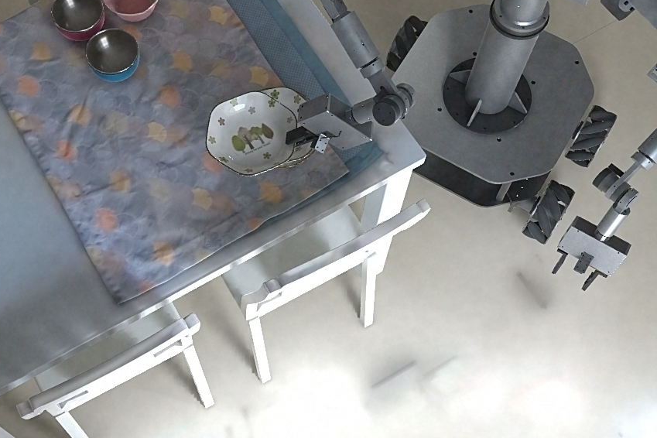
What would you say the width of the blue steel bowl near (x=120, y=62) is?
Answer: 0.13 m
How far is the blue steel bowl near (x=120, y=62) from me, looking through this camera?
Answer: 2.20 m
